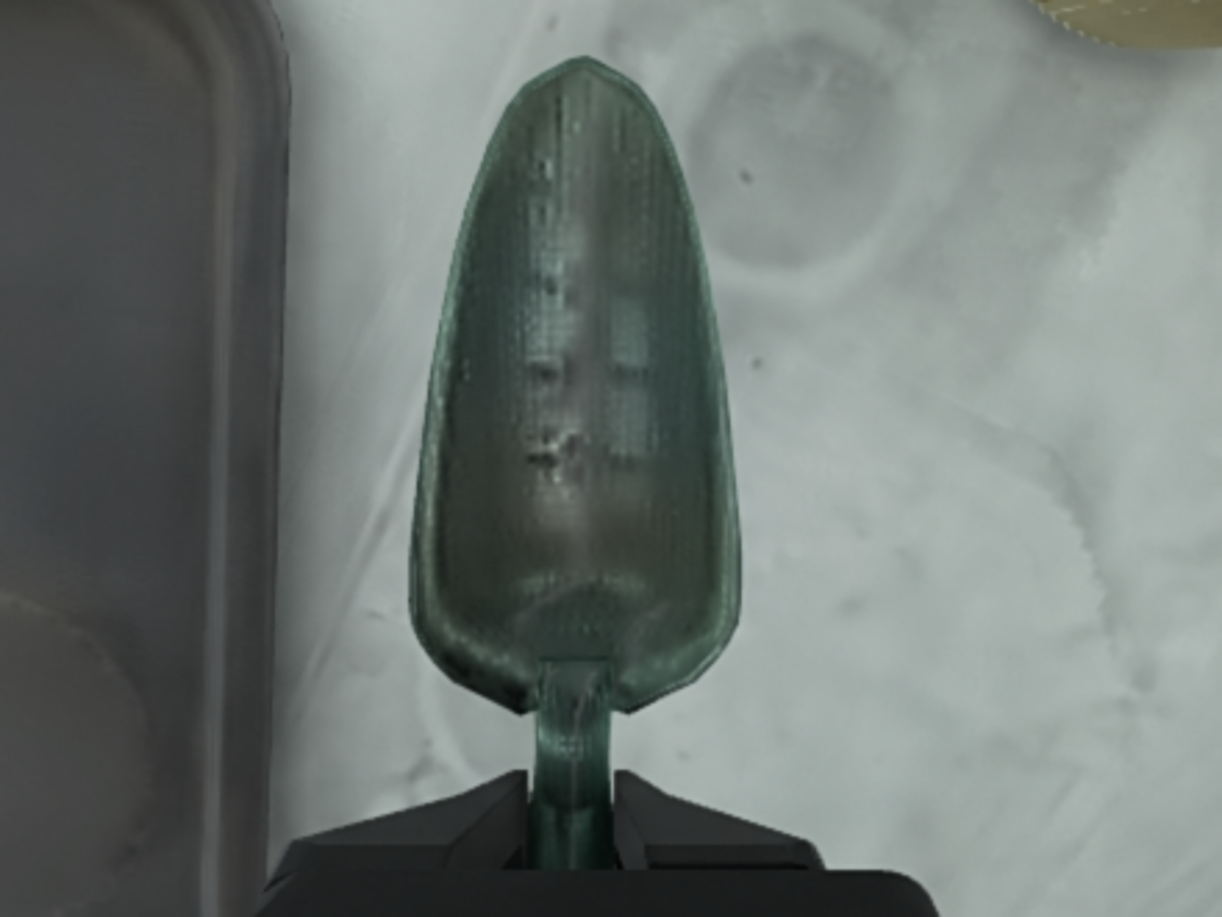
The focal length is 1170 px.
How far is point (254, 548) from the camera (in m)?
0.266
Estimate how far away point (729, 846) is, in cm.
12.6
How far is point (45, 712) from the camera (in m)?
0.293
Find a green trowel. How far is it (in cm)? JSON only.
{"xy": [573, 401], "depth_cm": 18.5}
